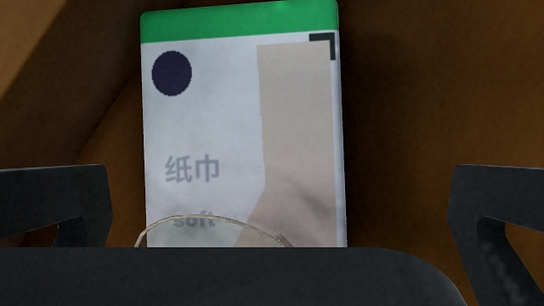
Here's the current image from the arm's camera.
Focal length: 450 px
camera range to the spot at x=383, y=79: 171mm
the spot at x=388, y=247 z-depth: 169mm
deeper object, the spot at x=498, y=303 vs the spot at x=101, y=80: The spot at x=101, y=80
